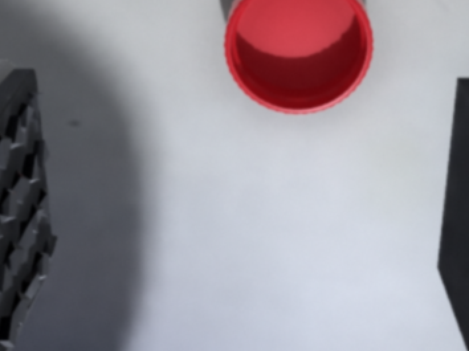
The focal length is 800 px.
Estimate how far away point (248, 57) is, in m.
0.175
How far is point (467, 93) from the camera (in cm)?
8.3
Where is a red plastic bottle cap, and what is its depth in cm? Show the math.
Location: (284, 20)
Endpoints: (224, 46), (372, 28)
Apparent size = sqrt((372 - 224)^2 + (46 - 28)^2) = 149 px
Real size: about 3.0 cm
Distance = focal length * real size / apparent size = 800 * 3.0 / 149 = 16.1 cm
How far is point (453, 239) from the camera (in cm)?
8.8
